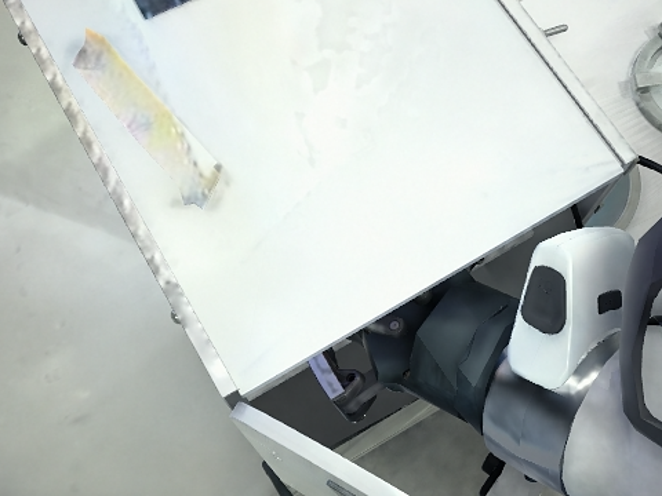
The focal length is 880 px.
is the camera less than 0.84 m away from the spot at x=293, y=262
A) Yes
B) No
A) Yes
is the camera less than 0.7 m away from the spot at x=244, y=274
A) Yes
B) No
A) Yes
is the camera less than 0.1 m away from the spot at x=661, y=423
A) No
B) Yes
A) No
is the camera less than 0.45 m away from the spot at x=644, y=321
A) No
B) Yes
B) Yes
